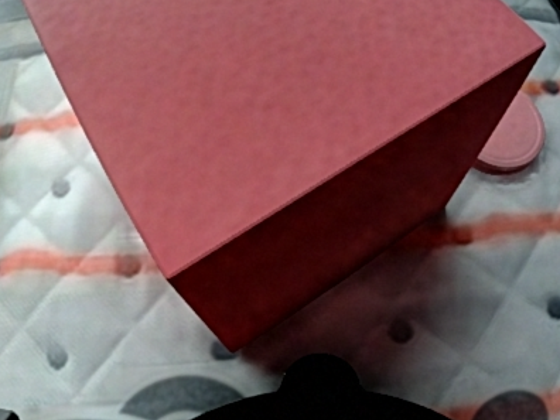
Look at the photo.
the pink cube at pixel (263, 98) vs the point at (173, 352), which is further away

the point at (173, 352)

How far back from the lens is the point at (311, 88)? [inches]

roughly 4 in

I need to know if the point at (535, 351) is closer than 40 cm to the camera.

yes

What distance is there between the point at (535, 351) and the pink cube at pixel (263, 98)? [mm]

roughly 144 mm

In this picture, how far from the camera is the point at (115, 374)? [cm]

roughly 18 cm

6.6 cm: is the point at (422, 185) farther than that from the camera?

yes

